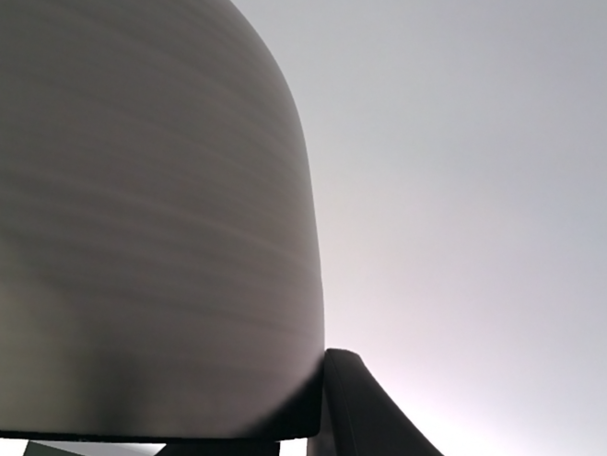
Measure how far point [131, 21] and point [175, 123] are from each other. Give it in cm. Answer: My estimate is 0.9 cm.
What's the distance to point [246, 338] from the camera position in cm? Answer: Approximately 7.9 cm.
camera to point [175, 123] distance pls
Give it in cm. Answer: 7.5 cm.
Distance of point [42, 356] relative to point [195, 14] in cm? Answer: approx 3.8 cm
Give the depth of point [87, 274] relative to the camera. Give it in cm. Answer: 6.5 cm from the camera.
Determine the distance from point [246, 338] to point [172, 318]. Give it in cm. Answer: ~1.0 cm
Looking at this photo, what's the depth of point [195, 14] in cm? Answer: I'd estimate 8.3 cm.
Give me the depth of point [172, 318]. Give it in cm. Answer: The camera is 7.0 cm from point [172, 318].
